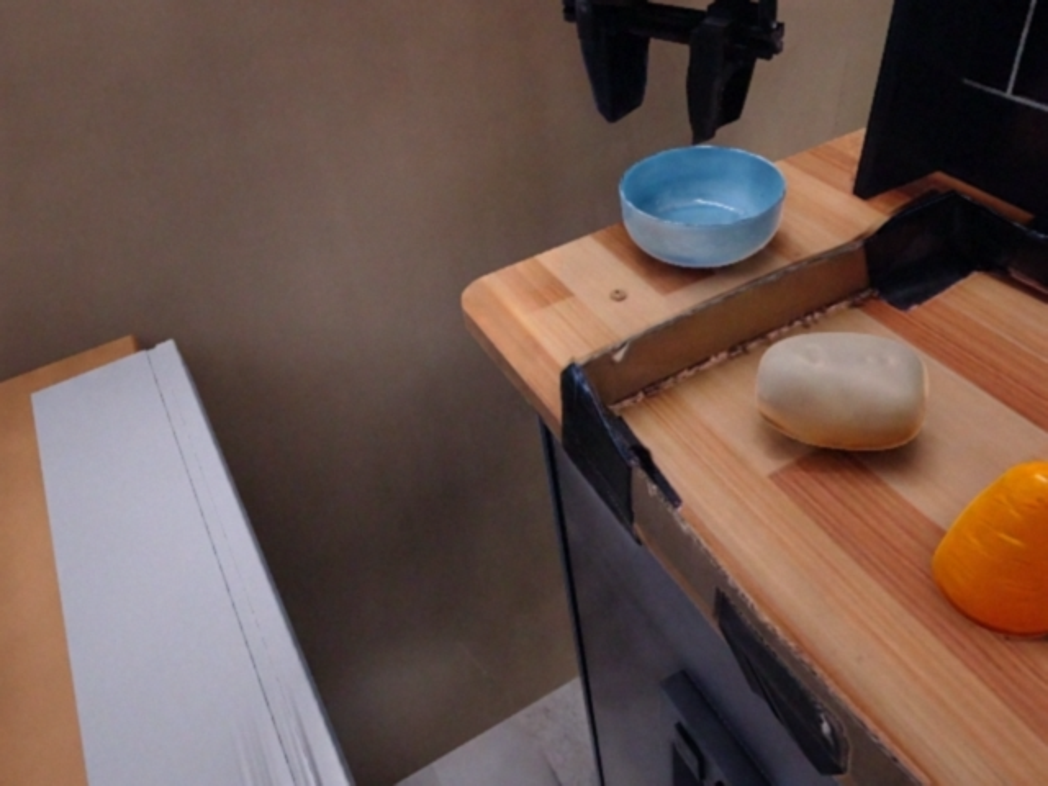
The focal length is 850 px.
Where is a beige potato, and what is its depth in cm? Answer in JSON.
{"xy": [801, 387], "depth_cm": 27.1}
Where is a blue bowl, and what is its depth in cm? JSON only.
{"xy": [701, 184], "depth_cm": 41.3}
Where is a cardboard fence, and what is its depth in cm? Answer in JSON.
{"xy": [945, 221], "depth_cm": 36.0}
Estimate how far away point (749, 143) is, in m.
0.542
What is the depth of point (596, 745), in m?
0.633
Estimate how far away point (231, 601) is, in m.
0.258
